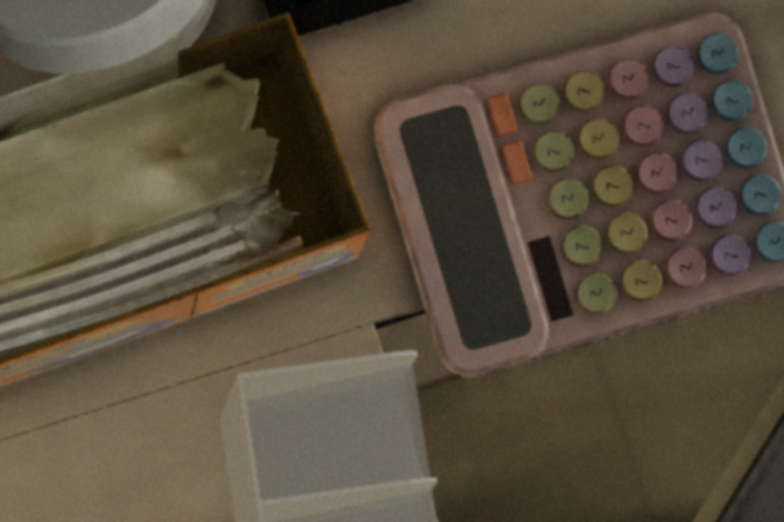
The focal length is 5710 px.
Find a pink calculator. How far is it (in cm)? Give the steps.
Pixel: (613, 128)
Endpoints: (406, 246), (774, 139)
Size in the image = √((774 − 406)² + (246 − 139)²) = 383 px
True size ≈ 16.6 cm
Depth = focal length × true size ÷ size in the image = 5710 × 16.6 ÷ 383 = 247.5 cm
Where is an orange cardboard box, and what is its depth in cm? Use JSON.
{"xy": [245, 54], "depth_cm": 244.3}
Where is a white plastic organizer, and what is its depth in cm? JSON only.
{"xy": [341, 459], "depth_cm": 222.8}
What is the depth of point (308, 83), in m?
2.385
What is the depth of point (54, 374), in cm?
245.0
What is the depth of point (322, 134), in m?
2.404
